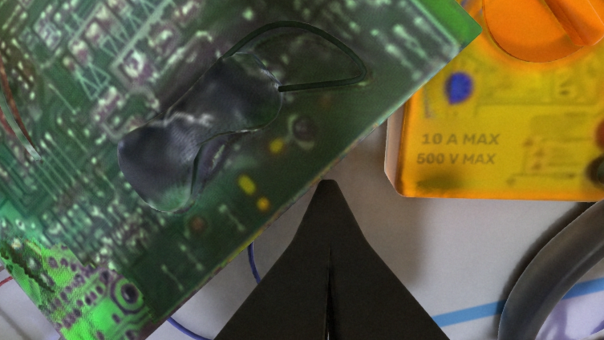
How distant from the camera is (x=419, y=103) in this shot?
3.82 inches

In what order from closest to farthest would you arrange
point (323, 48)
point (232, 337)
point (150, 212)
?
1. point (232, 337)
2. point (323, 48)
3. point (150, 212)

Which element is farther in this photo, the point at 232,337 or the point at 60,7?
the point at 60,7

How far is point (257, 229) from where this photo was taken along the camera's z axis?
3.64 inches

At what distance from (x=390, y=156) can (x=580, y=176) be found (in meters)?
0.06

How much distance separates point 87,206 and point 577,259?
0.18 m

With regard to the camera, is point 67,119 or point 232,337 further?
point 67,119

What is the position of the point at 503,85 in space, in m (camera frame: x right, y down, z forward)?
(0.061, -0.026, 0.093)

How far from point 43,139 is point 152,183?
45 mm

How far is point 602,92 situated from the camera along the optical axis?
0.09m

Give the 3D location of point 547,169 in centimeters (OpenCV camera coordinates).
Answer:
(8.0, 0.0, 10.2)

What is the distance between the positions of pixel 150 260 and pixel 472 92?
0.11 m

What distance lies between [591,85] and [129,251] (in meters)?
0.15

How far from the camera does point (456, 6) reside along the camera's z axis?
0.07 metres

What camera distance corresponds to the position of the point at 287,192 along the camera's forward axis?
8.8 centimetres

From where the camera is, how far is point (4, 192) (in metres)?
0.11

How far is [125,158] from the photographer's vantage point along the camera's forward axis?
0.300 feet

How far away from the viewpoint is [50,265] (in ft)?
0.37

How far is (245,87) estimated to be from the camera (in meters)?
0.08

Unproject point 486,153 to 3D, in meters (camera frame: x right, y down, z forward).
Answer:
(0.059, -0.005, 0.102)

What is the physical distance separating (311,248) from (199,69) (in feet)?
0.19

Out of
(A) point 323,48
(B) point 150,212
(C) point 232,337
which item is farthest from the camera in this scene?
(B) point 150,212
